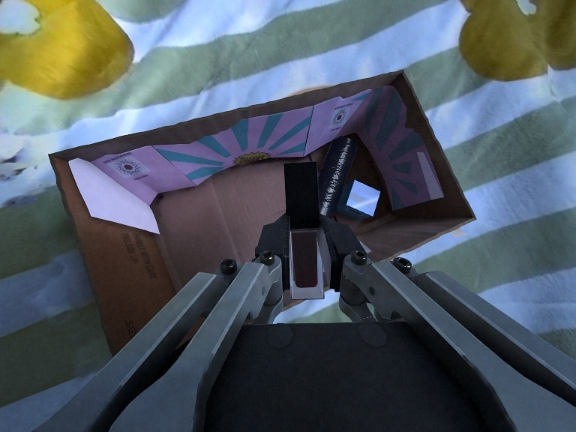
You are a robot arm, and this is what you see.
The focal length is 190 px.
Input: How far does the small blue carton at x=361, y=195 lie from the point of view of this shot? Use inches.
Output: 9.1 in
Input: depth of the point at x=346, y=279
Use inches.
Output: 2.7 in
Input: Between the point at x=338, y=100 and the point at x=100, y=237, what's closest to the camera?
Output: the point at x=100, y=237
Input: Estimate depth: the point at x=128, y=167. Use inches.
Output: 6.9 in
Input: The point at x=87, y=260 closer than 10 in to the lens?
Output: yep
